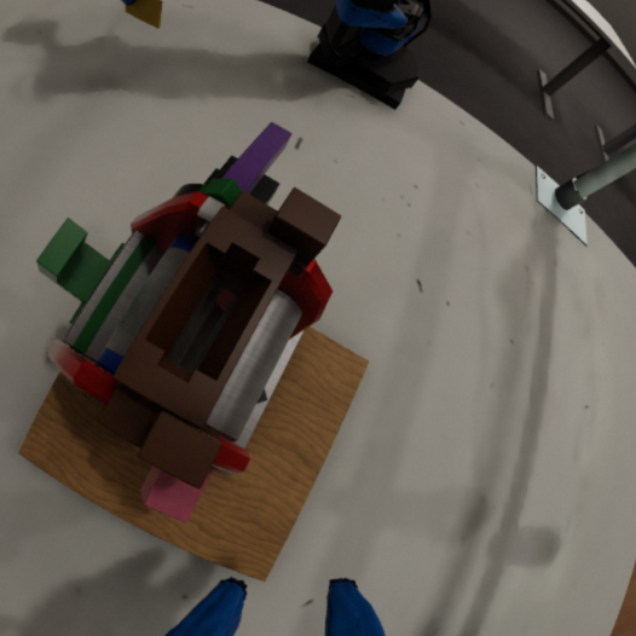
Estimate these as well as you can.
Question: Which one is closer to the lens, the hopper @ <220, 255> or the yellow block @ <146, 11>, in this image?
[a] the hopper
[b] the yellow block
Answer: a

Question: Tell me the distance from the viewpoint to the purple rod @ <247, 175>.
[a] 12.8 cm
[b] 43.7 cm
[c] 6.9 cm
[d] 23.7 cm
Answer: a

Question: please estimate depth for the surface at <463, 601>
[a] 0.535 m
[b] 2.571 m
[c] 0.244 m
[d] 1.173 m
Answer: c

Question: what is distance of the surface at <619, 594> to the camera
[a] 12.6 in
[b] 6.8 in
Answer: a

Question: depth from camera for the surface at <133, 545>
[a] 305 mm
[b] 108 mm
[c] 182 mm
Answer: c

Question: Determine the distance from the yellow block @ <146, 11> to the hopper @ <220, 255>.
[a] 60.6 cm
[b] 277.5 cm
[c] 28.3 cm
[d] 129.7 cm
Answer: c

